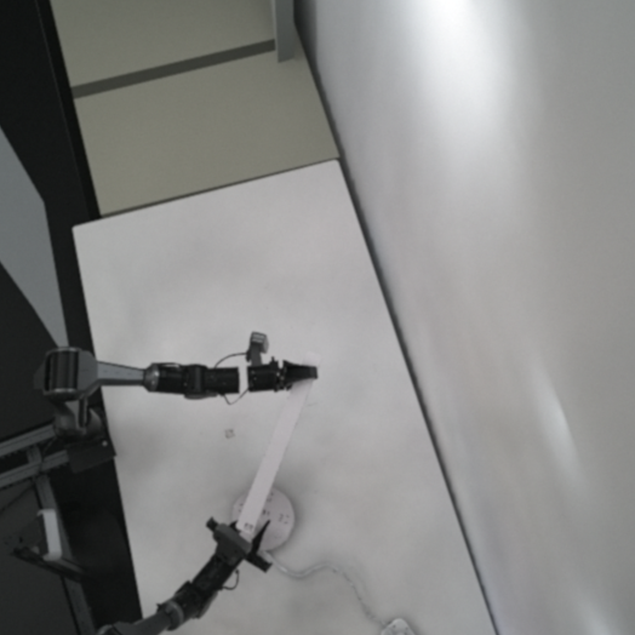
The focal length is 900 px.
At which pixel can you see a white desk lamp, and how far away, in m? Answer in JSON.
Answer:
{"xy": [262, 504], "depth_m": 1.760}

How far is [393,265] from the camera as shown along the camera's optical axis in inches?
86.50

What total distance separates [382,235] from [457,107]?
84.7 cm

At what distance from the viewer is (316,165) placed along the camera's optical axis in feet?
7.981

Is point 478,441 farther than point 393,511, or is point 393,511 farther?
point 393,511

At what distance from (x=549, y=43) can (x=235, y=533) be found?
3.837 feet

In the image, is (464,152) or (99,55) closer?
(464,152)

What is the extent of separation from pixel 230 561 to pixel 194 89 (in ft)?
4.406

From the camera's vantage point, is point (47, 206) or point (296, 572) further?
point (47, 206)

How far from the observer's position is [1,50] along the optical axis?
264.3cm

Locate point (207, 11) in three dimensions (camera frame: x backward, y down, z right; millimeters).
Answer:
(-2624, -882, -315)

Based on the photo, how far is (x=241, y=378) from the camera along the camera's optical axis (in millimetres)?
2204

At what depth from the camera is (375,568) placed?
6.672ft

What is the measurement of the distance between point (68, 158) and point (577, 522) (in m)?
1.773

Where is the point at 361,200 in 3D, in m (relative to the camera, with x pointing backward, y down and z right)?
(-2.408, -0.312, 0.119)

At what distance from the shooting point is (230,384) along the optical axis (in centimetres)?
182.2

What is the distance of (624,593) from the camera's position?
118.0cm

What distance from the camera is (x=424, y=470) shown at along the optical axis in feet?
6.954
